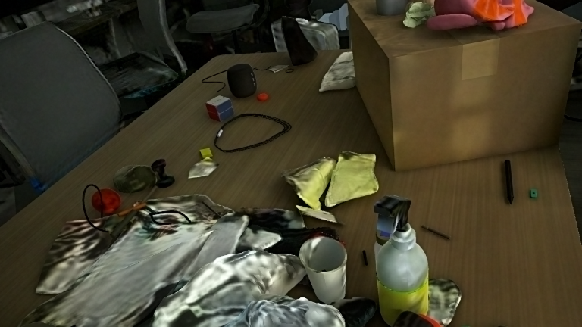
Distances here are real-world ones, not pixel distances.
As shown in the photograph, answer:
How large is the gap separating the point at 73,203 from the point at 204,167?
1.091ft

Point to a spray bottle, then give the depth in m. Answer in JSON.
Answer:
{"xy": [411, 289], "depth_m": 0.540}

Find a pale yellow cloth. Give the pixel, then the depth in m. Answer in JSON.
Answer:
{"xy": [349, 183], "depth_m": 0.828}

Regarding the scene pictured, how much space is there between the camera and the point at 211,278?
61.1 centimetres

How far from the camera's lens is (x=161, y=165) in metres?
0.982

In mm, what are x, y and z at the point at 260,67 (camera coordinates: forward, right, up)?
(1566, -116, 361)

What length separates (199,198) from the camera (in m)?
0.939

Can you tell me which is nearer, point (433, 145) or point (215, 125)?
point (433, 145)

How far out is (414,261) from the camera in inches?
20.83

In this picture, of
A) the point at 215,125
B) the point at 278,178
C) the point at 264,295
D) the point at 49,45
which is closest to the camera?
the point at 264,295

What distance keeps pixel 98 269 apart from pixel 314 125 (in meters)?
0.630

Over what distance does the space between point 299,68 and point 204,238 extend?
0.915m

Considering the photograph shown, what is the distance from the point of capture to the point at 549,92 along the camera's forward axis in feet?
2.647

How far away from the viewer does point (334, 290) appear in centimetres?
62.6

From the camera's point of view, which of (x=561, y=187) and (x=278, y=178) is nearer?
(x=561, y=187)

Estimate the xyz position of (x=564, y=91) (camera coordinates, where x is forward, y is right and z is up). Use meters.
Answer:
(0.807, 0.531, 0.139)

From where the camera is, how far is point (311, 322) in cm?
55.5

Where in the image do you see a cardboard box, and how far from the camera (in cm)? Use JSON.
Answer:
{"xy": [423, 117], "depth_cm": 82.7}

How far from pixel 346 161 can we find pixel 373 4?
0.444 metres

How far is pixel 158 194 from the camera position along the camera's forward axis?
0.990 metres
